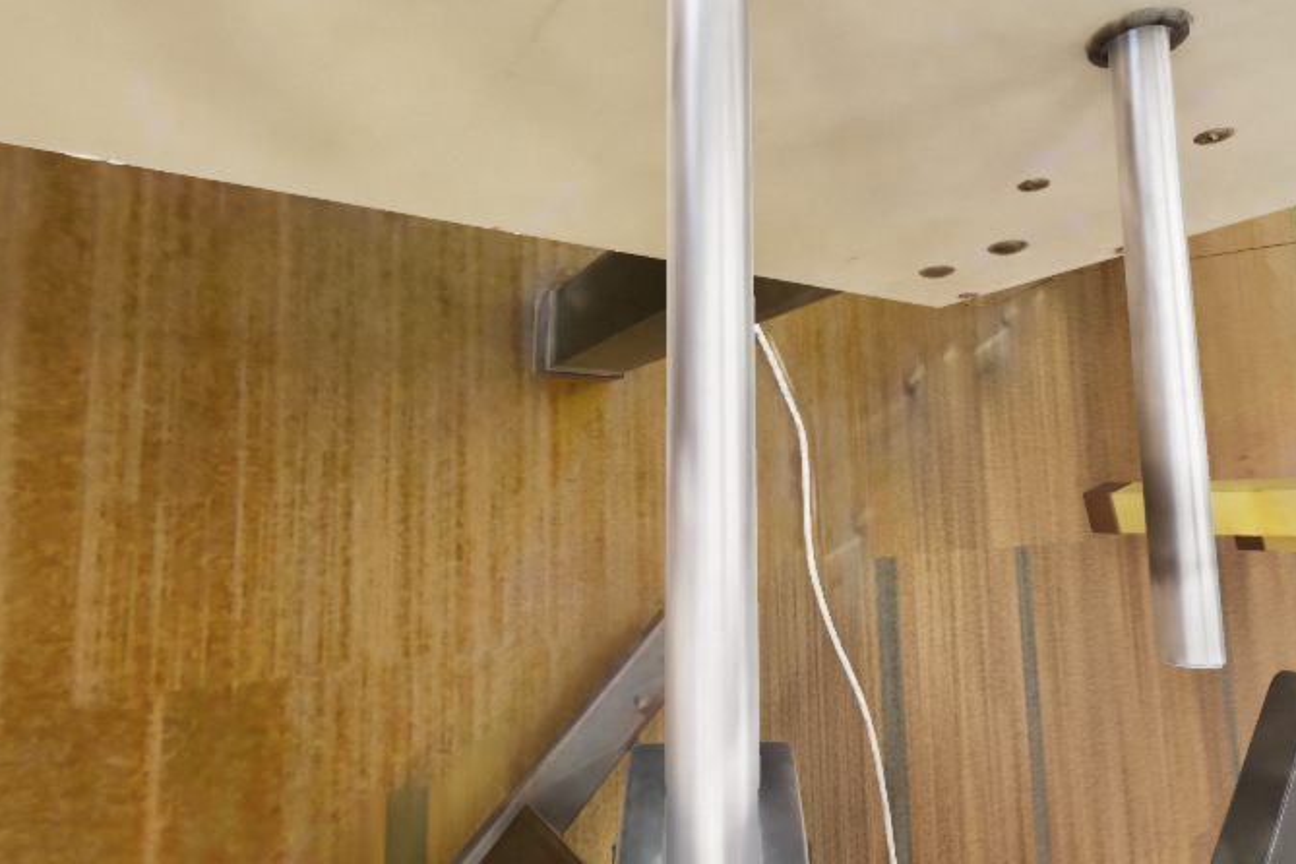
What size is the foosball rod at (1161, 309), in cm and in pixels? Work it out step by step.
Physical size ≈ 17.7 cm
Edges: (1138, 27), (1191, 668)
Apparent size = √((1191 - 1138)² + (668 - 27)²) = 643 px
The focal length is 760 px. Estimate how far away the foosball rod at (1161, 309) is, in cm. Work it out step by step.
Distance = focal length × physical size / apparent size = 760 × 17.7 / 643 = 20.9 cm
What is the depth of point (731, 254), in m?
0.131
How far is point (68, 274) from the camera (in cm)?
74.0
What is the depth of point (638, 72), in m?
0.243
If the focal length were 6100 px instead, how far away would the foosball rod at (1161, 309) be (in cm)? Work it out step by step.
Distance = focal length × physical size / apparent size = 6100 × 17.7 / 643 = 167.9 cm
